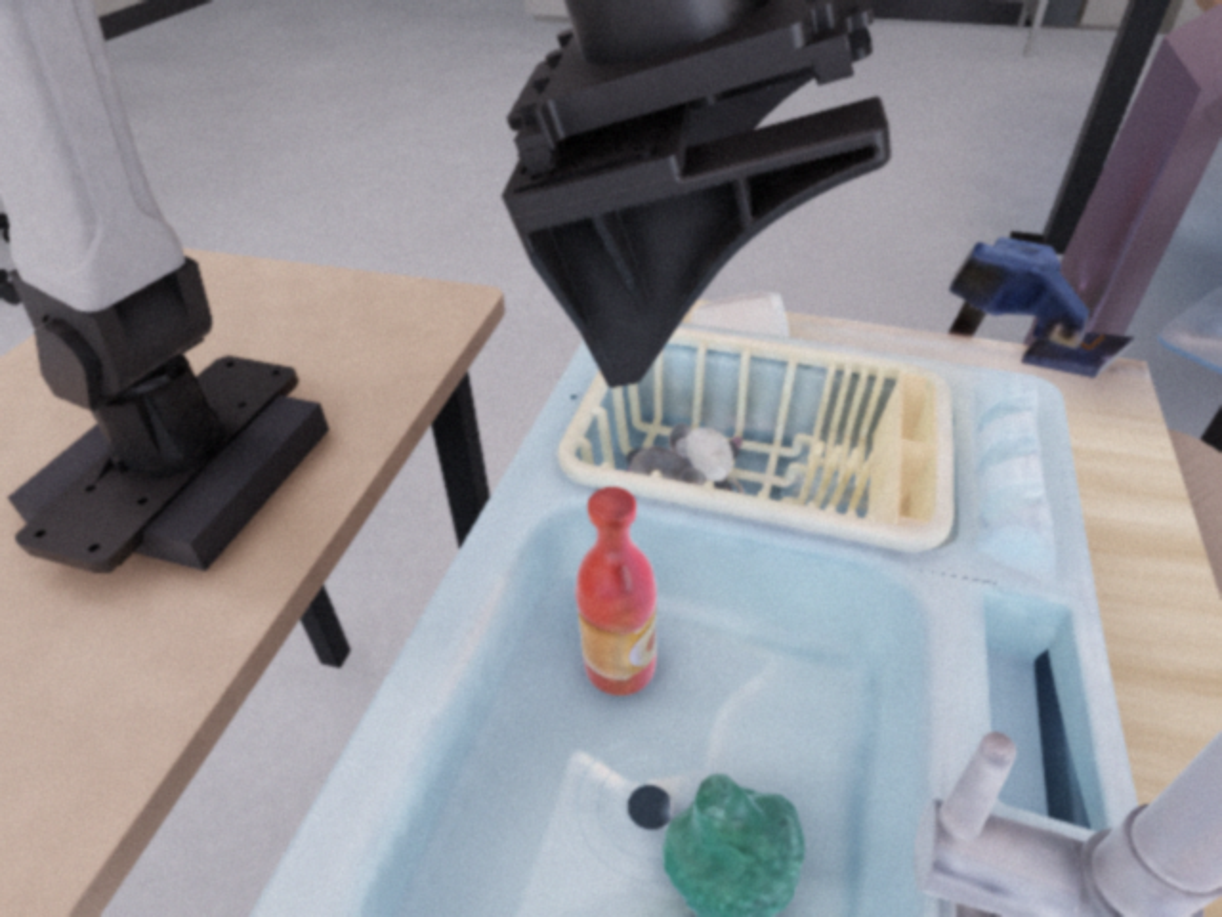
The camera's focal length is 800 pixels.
Query: what is distance of the blue clamp to the camera
Result: 54.9 centimeters.
Query: Does a 5.5 centimeters opening suffice to grasp the red bottle across its width? Write 1 for yes and 0 for no.
Result: 1
Query: hey which is further back, the green toy broccoli or the yellow dish rack at (915, 484)
Result: The yellow dish rack.
Query: Next, the distance between the yellow dish rack at (915, 484) and the blue clamp at (1020, 268).
Result: 23.5 centimeters.
